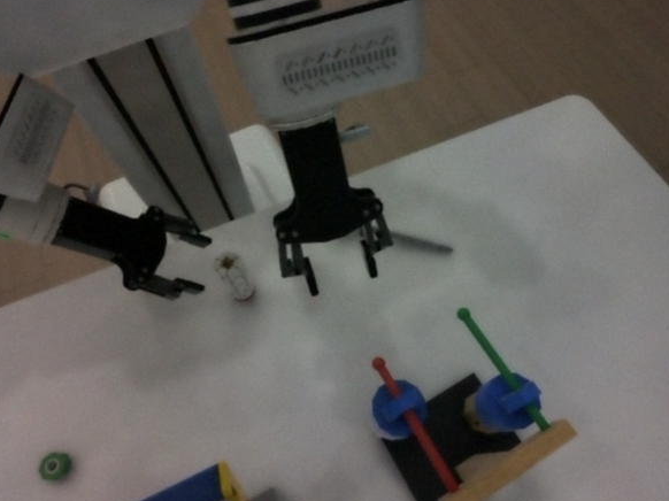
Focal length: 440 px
Q: What is the distance between the rack @ 448,467 and the octagonal cylinder @ 241,279, measured point to point in m? Format: JSON
A: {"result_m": 0.302}
Q: Given the octagonal cylinder @ 241,279 and pixel 374,120, return the one closer to the camera. Format: JSON
A: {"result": "octagonal cylinder @ 241,279"}
Q: How far do you reckon pixel 129,175 is from the collar @ 64,462 in m? Format: JSON
A: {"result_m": 0.457}
